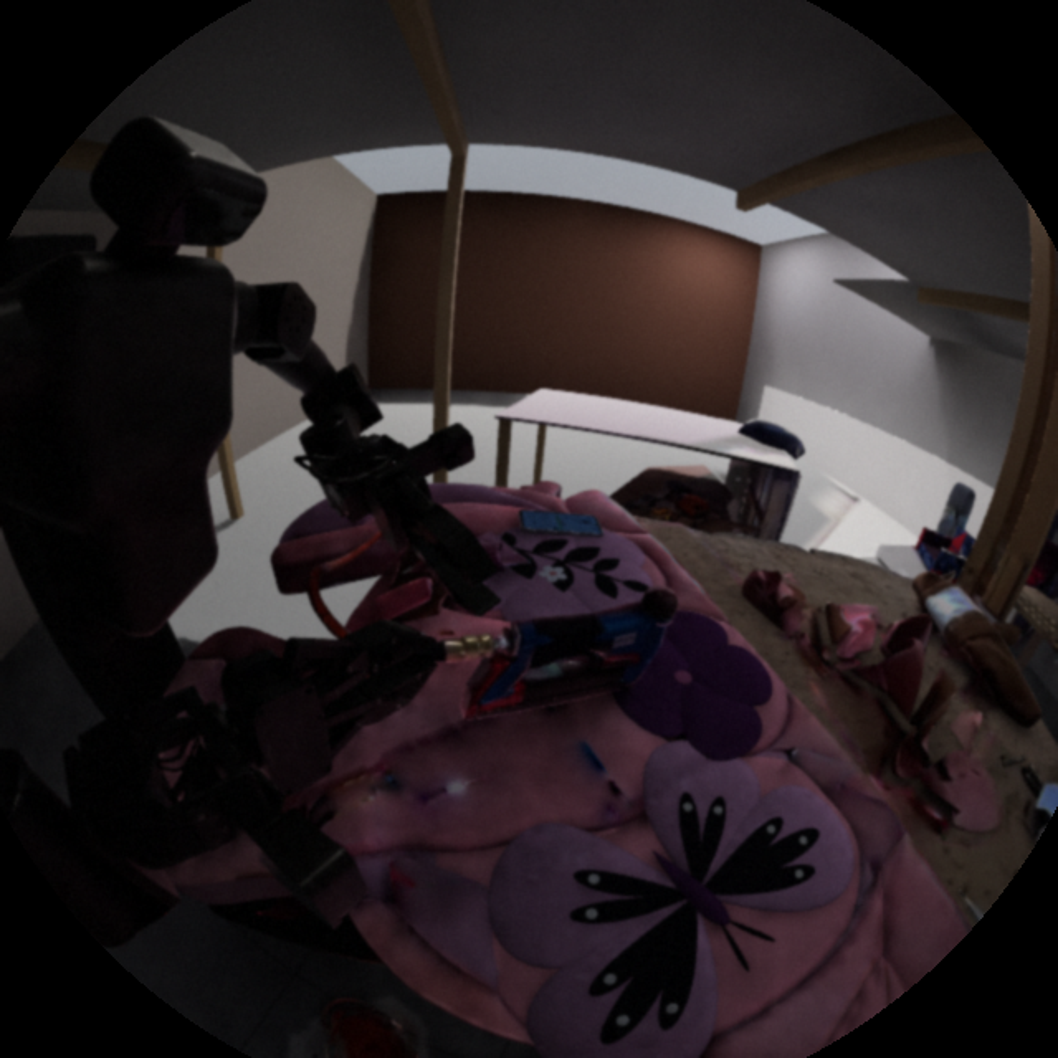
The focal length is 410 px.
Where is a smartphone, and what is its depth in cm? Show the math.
Pixel: (559, 528)
Edge pixels: (519, 520), (601, 527)
Span in pixels = √((601 − 519)² + (527 − 520)²) = 82 px
Real span ≈ 16.7 cm
Distance from the camera = focal length × real span / span in pixels = 410 × 16.7 / 82 = 83.5 cm
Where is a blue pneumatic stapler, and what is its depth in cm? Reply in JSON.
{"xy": [501, 690], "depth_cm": 36.8}
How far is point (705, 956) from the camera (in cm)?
18.3
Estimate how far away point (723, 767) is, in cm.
36.4
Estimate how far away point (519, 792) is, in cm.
32.5
